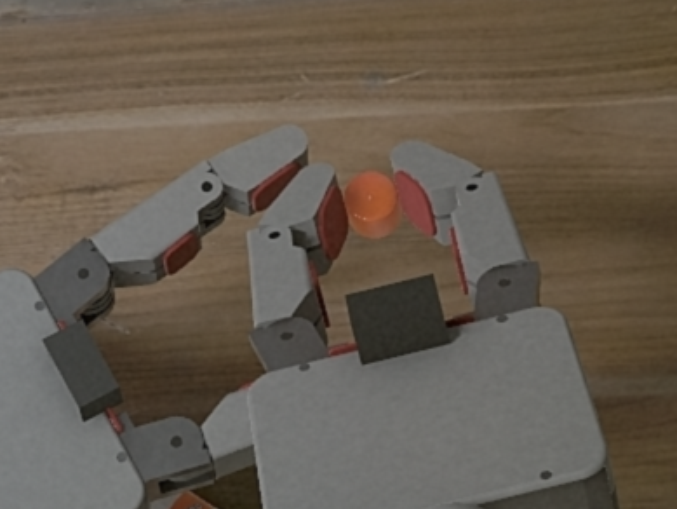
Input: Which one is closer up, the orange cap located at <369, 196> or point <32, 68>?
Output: the orange cap located at <369, 196>
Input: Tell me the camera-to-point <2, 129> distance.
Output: 157 centimetres
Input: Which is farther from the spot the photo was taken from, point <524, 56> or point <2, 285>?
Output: point <524, 56>
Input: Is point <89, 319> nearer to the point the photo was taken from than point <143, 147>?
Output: yes
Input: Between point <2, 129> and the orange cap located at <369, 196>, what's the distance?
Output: 35 centimetres
